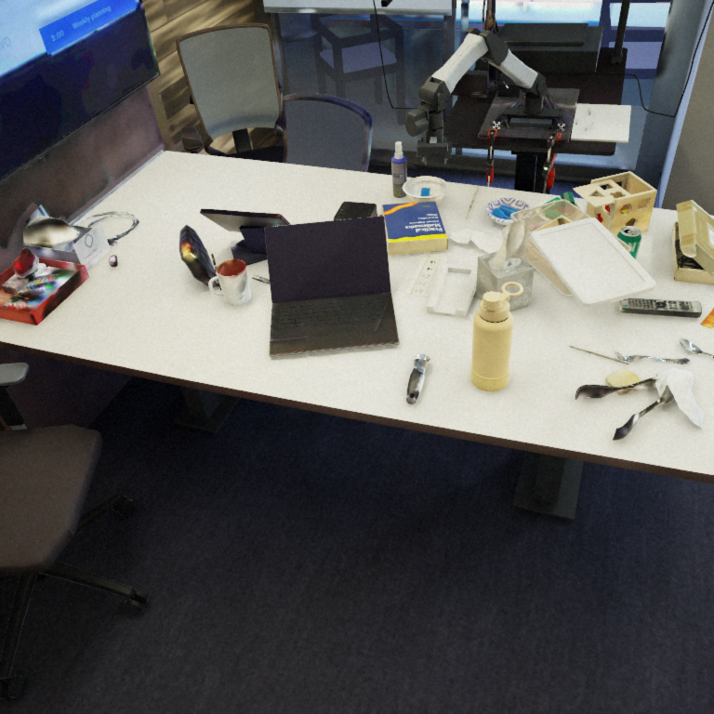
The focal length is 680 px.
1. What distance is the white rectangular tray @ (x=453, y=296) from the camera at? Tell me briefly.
191 cm.
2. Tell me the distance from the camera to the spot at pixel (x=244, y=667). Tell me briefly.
Estimated at 193 cm.
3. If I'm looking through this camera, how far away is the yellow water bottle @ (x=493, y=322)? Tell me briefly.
151 cm, roughly.
